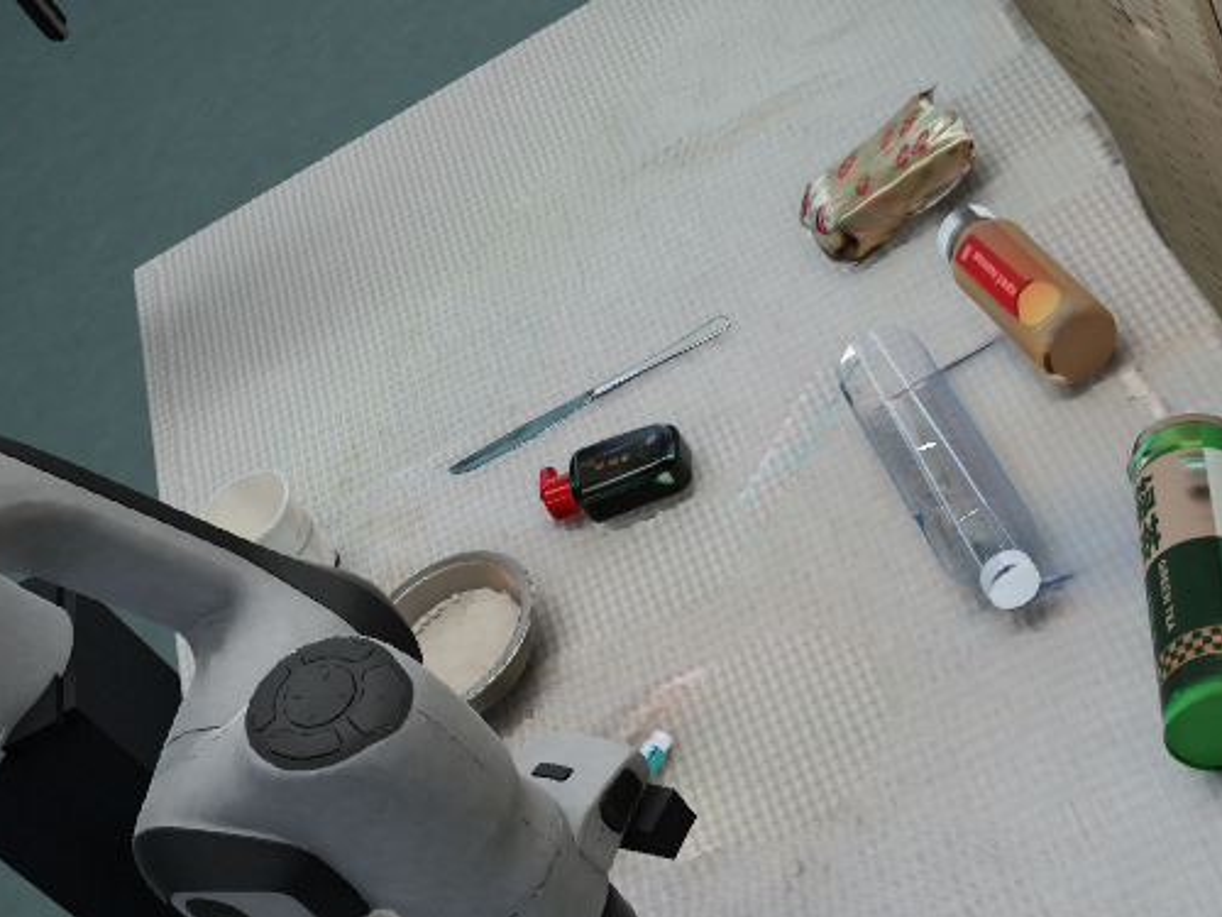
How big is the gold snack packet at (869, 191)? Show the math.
True size ≈ 12.5 cm
Endpoints: (811, 231), (965, 125)
Apparent size = √((965 − 811)² + (231 − 125)²) = 187 px
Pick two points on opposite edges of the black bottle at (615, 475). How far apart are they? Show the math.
True size ≈ 8.5 cm
Endpoints: (569, 493), (691, 448)
Apparent size = √((691 − 569)² + (493 − 448)²) = 130 px
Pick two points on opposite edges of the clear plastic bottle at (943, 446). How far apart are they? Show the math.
True size ≈ 5.7 cm
Endpoints: (892, 478), (974, 427)
Apparent size = √((974 − 892)² + (478 − 427)²) = 97 px
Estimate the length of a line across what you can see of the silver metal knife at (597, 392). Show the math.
True size ≈ 22.1 cm
Endpoints: (452, 474), (727, 320)
Apparent size = √((727 − 452)² + (474 − 320)²) = 315 px
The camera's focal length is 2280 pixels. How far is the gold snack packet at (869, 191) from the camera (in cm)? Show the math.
Depth = focal length × true size / apparent size = 2280 × 12.5 / 187 = 152.4 cm
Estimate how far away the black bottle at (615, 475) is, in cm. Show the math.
Depth = focal length × true size / apparent size = 2280 × 8.5 / 130 = 149.1 cm
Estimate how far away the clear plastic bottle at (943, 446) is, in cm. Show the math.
Depth = focal length × true size / apparent size = 2280 × 5.7 / 97 = 134.0 cm
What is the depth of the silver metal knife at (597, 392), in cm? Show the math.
Depth = focal length × true size / apparent size = 2280 × 22.1 / 315 = 160.0 cm
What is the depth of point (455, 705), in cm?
97.1
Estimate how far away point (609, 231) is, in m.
1.692
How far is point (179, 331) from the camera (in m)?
1.855
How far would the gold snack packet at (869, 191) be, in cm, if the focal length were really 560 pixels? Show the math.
Depth = focal length × true size / apparent size = 560 × 12.5 / 187 = 37.4 cm
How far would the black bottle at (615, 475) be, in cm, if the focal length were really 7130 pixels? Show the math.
Depth = focal length × true size / apparent size = 7130 × 8.5 / 130 = 466.2 cm
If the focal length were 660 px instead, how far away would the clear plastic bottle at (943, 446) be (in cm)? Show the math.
Depth = focal length × true size / apparent size = 660 × 5.7 / 97 = 38.8 cm
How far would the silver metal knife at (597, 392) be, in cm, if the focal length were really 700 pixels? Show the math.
Depth = focal length × true size / apparent size = 700 × 22.1 / 315 = 49.1 cm
